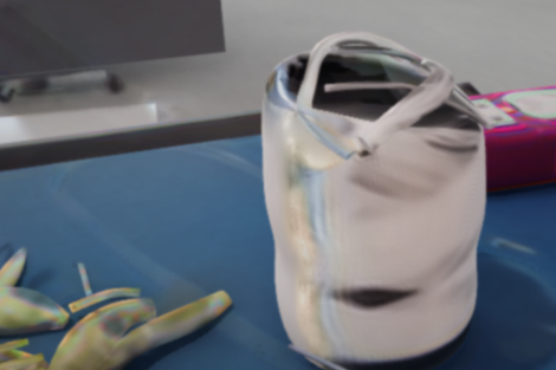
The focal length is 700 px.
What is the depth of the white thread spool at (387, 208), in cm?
22.1
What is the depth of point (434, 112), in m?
0.223
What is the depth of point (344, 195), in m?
0.199
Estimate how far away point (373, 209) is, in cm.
19.9
